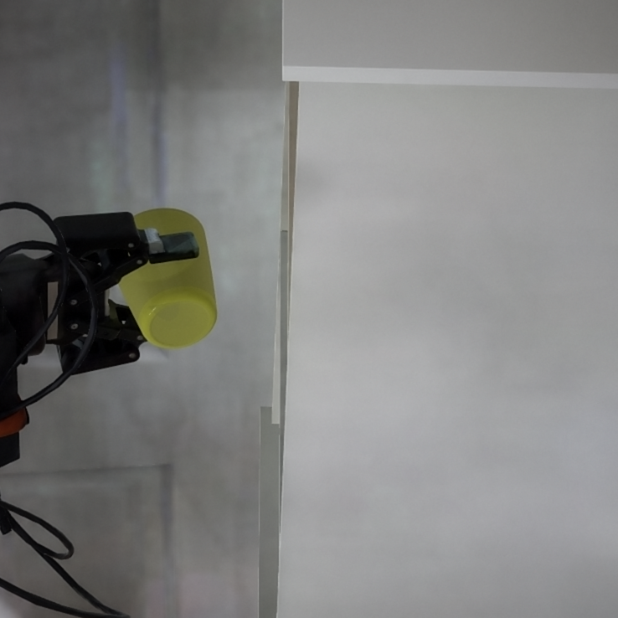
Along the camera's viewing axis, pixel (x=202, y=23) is 1.88 metres out.
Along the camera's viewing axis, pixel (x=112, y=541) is 2.43 metres out.
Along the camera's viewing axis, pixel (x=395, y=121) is 1.22 metres out.
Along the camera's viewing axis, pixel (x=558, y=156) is 1.24 metres out.
